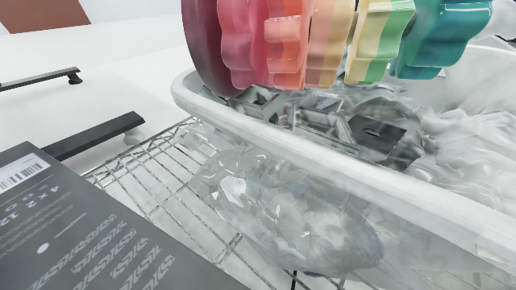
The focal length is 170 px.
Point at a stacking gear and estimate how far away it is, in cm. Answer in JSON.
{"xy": [330, 37], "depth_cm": 14.5}
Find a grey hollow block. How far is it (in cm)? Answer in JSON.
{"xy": [264, 97], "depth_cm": 16.1}
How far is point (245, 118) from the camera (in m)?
0.140
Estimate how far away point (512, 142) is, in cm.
13.6
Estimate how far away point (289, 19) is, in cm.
14.2
